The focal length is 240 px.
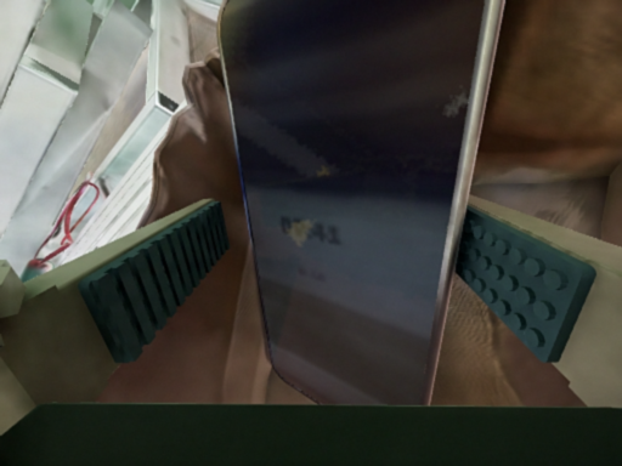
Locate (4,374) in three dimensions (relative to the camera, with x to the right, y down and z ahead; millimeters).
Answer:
(-40, 18, 32)

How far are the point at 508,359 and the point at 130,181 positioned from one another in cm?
38.9

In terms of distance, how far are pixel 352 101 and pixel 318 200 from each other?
0.030 m

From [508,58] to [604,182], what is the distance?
0.262 feet

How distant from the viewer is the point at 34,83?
30.0cm

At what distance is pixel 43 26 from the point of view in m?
0.356

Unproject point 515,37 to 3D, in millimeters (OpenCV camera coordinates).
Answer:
(51, -49, 60)

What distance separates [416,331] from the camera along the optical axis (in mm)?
75

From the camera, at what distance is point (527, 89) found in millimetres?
70

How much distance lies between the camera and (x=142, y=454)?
0.054ft

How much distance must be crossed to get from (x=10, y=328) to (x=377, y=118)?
0.246 ft

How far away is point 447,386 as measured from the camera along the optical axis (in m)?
0.112

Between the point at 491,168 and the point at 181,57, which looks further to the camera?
the point at 181,57

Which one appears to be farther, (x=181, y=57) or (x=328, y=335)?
(x=181, y=57)

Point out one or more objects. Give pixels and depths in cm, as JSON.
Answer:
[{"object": "long white profile", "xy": [88, 244], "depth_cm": 33.9}]

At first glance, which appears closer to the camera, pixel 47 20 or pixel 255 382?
pixel 255 382

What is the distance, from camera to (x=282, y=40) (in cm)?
6.7

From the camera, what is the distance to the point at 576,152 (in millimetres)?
85
